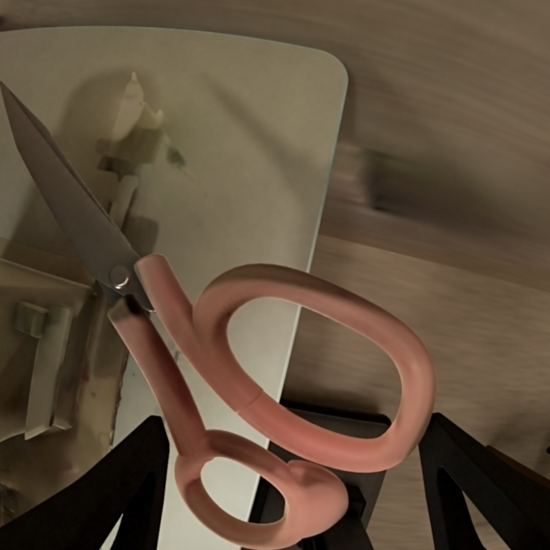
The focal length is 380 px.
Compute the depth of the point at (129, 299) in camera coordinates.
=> about 3.6 inches
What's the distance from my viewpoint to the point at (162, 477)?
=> about 3.4 inches
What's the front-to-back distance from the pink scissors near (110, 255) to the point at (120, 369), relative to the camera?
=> about 6.3 inches
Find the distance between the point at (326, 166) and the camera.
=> about 10.6 inches
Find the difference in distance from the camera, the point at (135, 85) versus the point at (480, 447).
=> about 8.1 inches
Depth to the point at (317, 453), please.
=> about 3.3 inches
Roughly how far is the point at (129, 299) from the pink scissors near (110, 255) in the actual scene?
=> about 0.5 inches
